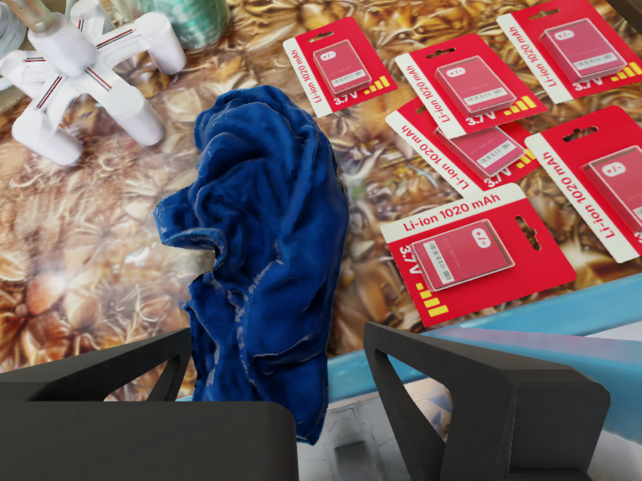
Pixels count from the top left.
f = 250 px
Input: Work out how far the blue cloth at (276, 212) is from the red battery pack at (461, 98).
Output: 18.4 centimetres.
Input: What is the depth value of the blue cloth at (276, 212)?
Output: 16.8 centimetres.
Input: Please determine how far apart the white star-shaped plug adapter at (89, 52) and the spot at (127, 203) are.
Output: 14.5 centimetres.
Input: The red battery pack at (461, 98) is it farther from camera than the spot at (72, 363)?
Output: Yes.
Input: What is the Euclidean distance between the spot at (290, 59) and the spot at (72, 363)?
Output: 30.7 centimetres.
